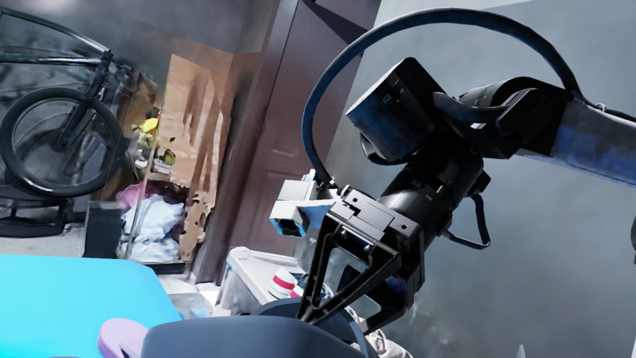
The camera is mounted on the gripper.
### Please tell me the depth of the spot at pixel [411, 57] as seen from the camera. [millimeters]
307 millimeters

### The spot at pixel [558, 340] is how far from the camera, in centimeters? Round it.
77 centimeters

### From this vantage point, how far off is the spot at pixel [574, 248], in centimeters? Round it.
78 centimeters

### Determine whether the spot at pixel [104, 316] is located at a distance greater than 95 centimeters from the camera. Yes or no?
no

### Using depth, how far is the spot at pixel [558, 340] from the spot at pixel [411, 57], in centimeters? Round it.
76 centimeters

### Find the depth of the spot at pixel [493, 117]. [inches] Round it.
11 inches

